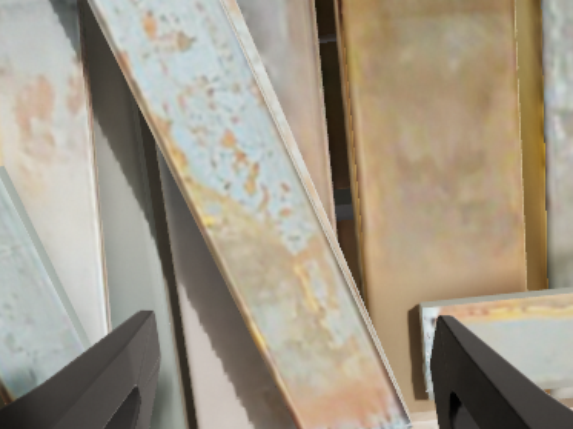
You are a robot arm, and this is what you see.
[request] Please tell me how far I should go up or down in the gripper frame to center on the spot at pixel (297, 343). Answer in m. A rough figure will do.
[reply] 0.07 m down.
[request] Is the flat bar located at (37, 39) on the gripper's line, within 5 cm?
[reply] No.
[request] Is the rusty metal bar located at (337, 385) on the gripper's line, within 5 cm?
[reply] No.
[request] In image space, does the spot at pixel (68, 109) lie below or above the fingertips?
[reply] Above.
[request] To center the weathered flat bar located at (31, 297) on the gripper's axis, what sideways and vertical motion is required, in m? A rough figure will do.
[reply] 0.11 m to the left and 0.07 m down.
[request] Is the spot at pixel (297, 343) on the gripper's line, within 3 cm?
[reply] No.
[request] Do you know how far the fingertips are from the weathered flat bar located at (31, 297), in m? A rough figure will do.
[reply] ~0.16 m.
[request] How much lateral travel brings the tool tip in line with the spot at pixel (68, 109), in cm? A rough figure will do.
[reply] 9 cm to the left.
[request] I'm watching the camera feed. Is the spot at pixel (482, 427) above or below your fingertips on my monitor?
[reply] Below.
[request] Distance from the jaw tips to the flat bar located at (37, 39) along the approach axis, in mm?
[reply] ~131 mm.
